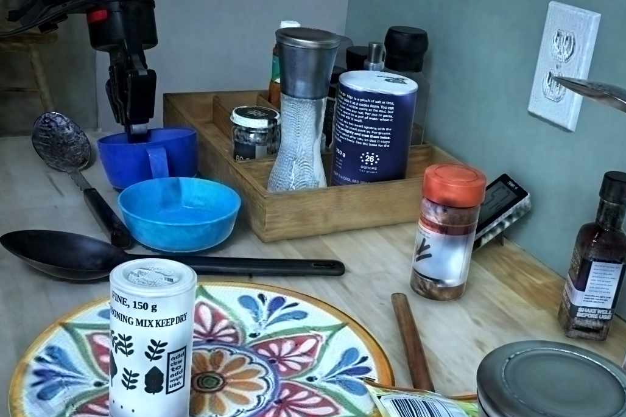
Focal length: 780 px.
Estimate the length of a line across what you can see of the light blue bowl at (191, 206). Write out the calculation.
True size ≈ 10.5 cm
Opposite edges: (122, 214), (236, 214)
Apparent size = 236 − 122 = 114 px
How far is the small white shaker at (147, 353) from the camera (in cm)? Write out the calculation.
True size ≈ 4.8 cm
Opposite edges: (109, 353), (191, 355)
Apparent size = √((191 − 109)² + (355 − 353)²) = 82 px
Distance from the camera = focal length × true size / apparent size = 780 × 4.8 / 82 = 45.7 cm
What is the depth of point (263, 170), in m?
0.860
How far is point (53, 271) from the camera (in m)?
0.655
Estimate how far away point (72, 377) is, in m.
0.542
